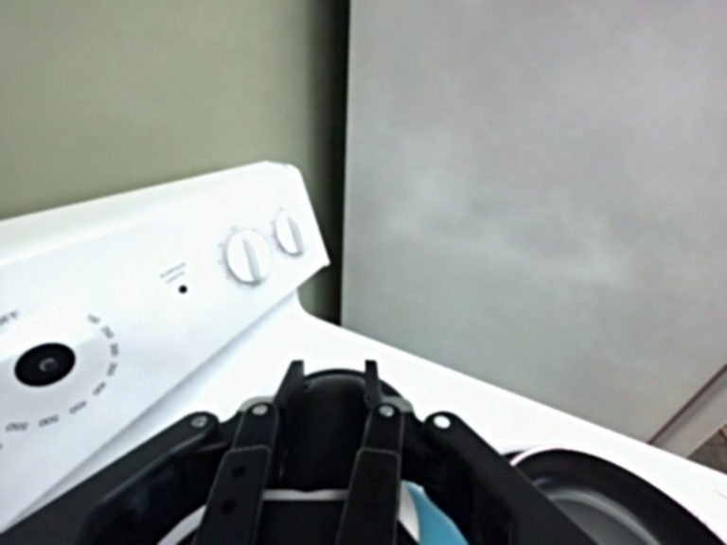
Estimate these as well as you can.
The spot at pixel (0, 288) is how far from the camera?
16.2 cm

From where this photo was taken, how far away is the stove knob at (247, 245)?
28.7 cm

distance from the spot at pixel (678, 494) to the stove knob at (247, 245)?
50.9 cm

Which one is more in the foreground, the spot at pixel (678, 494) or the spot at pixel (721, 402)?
the spot at pixel (678, 494)

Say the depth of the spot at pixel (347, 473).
10.4 cm

